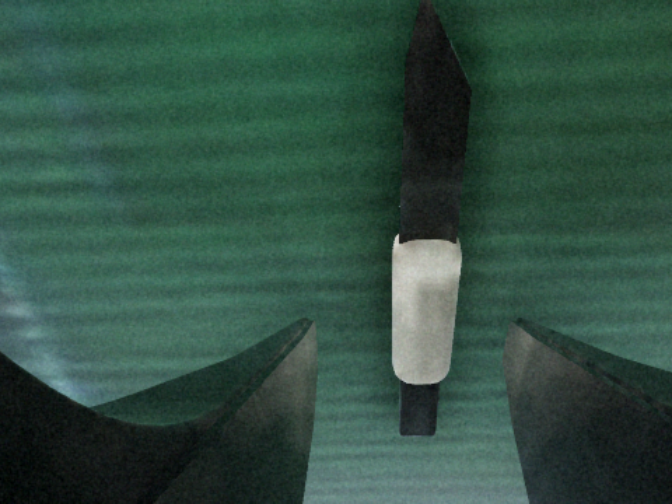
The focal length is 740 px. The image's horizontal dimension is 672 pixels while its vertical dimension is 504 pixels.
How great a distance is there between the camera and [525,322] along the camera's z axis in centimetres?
12.0

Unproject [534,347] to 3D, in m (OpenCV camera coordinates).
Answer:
(0.029, 0.014, 0.107)

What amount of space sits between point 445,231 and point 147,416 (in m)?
0.063

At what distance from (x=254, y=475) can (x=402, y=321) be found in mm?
52

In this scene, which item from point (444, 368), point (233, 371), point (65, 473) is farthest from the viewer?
point (444, 368)

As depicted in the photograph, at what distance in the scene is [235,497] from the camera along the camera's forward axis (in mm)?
69

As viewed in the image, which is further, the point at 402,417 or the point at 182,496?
the point at 402,417

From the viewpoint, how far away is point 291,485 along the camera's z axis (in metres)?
0.104

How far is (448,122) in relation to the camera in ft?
0.318

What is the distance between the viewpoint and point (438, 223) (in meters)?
0.111

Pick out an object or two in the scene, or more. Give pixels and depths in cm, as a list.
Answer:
- trimming knife [427,284]: 11.5 cm

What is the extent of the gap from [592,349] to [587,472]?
0.055 ft

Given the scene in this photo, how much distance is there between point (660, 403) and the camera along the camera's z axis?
66 mm

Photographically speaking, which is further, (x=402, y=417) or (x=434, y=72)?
(x=402, y=417)

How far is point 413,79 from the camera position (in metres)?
0.092

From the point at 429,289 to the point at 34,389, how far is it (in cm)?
8.8

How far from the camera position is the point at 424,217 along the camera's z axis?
0.111 metres

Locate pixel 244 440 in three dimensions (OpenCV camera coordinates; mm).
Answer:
(-9, 18, 72)
